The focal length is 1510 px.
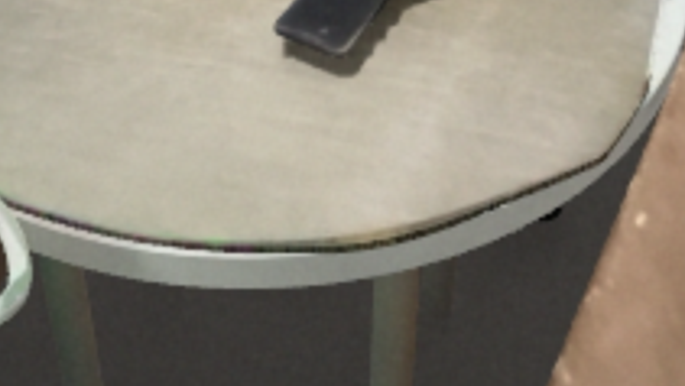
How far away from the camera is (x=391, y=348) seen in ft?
4.968

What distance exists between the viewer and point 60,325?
5.302ft

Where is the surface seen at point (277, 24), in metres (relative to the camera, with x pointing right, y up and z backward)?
(-0.056, 0.145, -1.291)

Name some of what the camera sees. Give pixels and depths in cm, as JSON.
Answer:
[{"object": "black smartphone", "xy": [319, 14], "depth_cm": 129.9}]

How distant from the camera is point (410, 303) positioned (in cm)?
147.1

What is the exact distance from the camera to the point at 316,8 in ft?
4.281

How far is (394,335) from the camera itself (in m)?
1.500

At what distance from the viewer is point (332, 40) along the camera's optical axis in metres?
1.277

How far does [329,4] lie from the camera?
4.290 feet

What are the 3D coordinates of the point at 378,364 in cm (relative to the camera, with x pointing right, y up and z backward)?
(3.5, -17.3, -154.2)

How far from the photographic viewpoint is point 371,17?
1.297m
